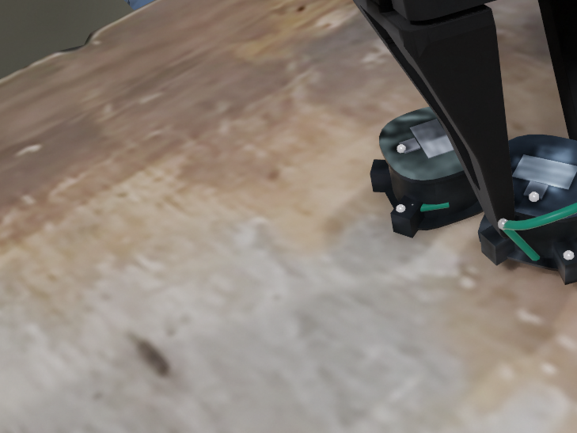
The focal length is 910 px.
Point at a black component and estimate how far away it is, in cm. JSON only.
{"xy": [575, 216], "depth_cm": 24.3}
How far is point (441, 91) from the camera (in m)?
0.208
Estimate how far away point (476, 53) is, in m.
0.204
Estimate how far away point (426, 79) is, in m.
0.206
